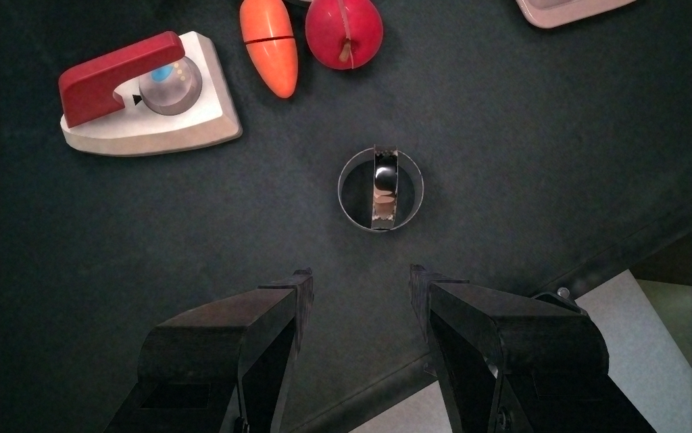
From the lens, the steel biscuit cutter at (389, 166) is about 0.209m away.
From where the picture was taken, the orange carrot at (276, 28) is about 0.258m away.
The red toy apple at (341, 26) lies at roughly 0.241m from the camera.
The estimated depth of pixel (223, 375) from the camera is 0.075m.
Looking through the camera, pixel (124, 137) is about 0.262m away.
